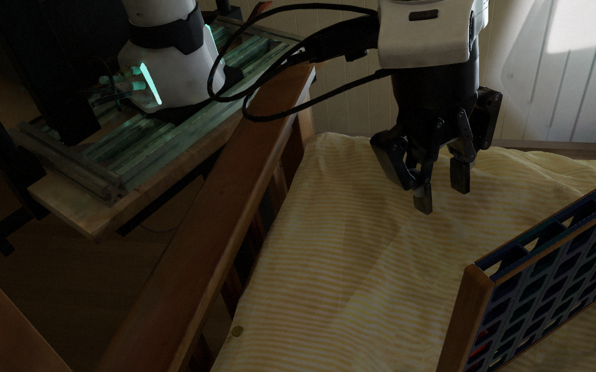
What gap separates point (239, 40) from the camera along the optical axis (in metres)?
1.104

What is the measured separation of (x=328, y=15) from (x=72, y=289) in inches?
50.34

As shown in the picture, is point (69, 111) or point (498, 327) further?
point (69, 111)

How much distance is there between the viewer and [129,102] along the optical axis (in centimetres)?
92.1

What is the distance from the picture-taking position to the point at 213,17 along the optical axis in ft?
3.674

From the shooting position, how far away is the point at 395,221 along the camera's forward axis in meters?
0.652

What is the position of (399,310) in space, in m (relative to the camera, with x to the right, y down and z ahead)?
(0.113, 0.139, 0.573)

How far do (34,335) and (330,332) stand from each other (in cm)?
32.0

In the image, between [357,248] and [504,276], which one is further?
[357,248]

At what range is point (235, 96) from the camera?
46.6 cm

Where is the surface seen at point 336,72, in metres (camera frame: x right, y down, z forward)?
(0.144, -0.421, 1.921)

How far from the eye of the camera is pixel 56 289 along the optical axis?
1.758 meters

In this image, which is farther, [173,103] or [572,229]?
[173,103]

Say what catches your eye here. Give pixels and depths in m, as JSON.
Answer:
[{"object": "blue gameboard", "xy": [543, 280], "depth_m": 0.374}]

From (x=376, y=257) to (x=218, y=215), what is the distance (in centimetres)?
19.3

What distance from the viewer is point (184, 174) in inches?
33.77

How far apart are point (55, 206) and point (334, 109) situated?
1.375m

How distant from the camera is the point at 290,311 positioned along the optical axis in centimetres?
58.6
